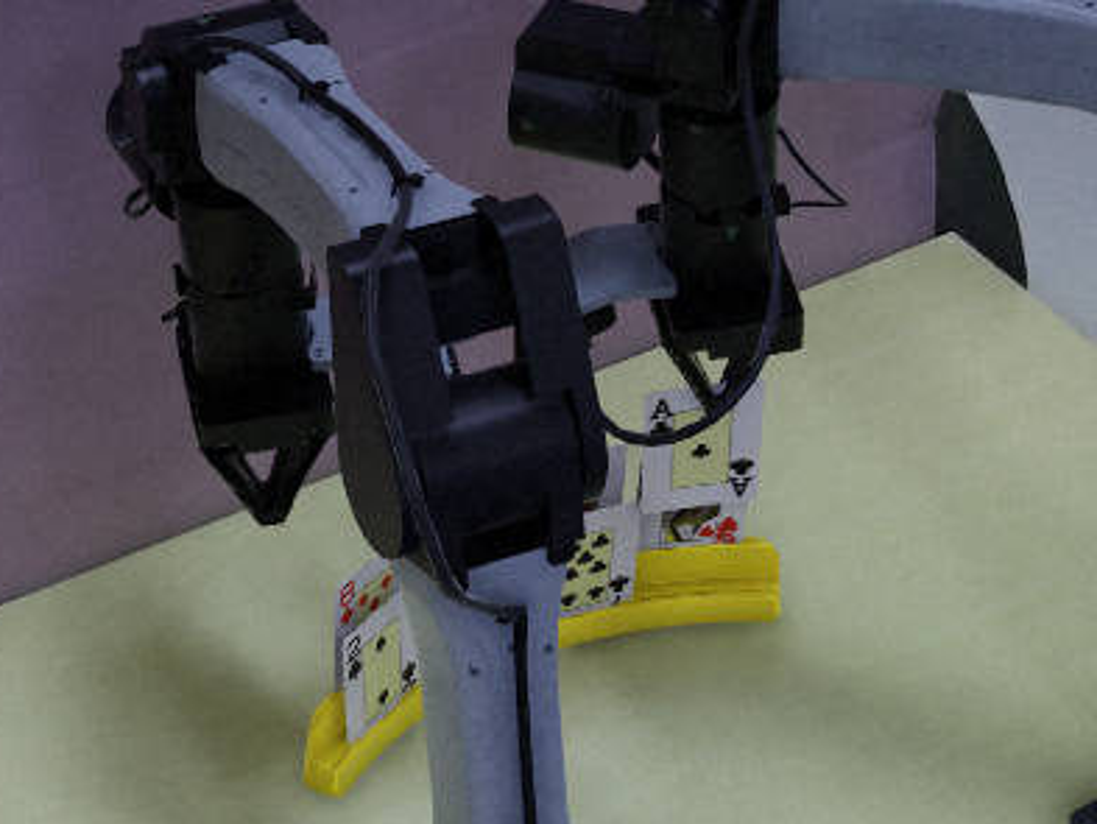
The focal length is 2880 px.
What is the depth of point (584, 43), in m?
1.362
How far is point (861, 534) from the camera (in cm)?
169.5
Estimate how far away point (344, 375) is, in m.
1.125
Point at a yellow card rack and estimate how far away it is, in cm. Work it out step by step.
Position in the image: (738, 585)
Opposite edges: (662, 547), (671, 625)
Size in the image = sqrt((671 - 662)^2 + (625 - 547)^2) = 79 px
Physical size: about 4.6 cm
Distance = focal length * physical size / size in the image = 2880 * 4.6 / 79 = 167.7 cm
